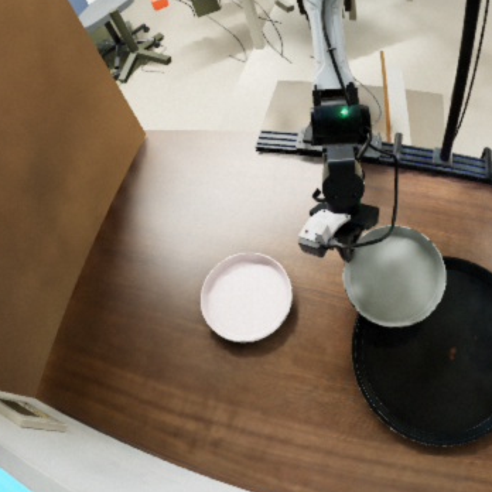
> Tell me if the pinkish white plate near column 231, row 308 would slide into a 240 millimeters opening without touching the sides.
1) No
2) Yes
2) Yes
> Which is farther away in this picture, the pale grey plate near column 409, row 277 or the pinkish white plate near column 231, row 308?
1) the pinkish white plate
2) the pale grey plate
1) the pinkish white plate
